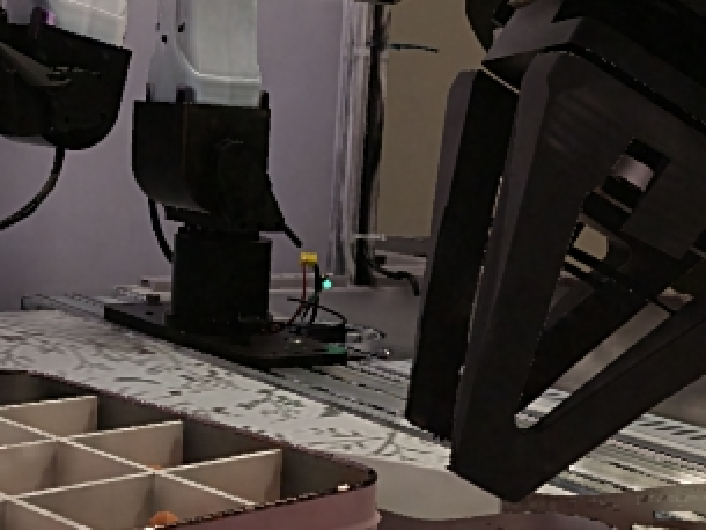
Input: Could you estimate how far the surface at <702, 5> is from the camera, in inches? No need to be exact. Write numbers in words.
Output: Nine inches.
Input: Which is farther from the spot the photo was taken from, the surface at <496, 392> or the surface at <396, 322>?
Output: The surface at <396, 322>.
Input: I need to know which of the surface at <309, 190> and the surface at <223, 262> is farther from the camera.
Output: The surface at <309, 190>.
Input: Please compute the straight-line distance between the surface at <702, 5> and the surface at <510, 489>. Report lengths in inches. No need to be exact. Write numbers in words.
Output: Four inches.
